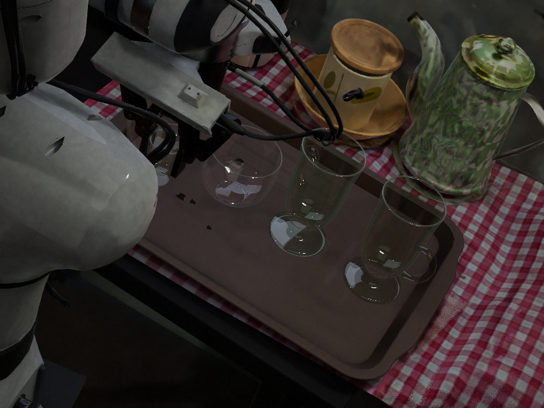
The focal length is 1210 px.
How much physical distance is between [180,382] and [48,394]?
37.94 inches

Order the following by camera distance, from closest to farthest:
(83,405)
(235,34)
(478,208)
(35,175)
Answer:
(35,175) < (235,34) < (478,208) < (83,405)

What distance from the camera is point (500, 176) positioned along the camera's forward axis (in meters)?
1.602

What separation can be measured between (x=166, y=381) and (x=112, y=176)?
1305 millimetres

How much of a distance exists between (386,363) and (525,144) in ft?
1.450

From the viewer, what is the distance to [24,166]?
831mm

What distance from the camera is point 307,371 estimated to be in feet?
4.211

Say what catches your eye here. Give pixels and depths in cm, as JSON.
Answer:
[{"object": "teapot lid", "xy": [500, 67], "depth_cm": 142.2}, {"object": "wooden mug lid", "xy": [355, 51], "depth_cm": 150.5}, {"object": "green patterned teapot", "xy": [444, 130], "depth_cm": 147.8}]

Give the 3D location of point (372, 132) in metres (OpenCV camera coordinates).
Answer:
(0.131, -0.093, 1.565)

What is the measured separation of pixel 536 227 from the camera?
4.992 feet

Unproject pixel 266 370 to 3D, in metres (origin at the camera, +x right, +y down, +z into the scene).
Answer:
(-0.006, 0.177, 1.283)

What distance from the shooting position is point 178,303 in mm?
1298

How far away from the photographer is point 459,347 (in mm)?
1354

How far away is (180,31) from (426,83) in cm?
54.6

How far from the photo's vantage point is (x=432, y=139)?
4.903ft

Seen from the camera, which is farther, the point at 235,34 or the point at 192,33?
the point at 235,34

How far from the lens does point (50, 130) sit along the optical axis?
0.839m

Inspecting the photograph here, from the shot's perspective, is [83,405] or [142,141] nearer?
[142,141]
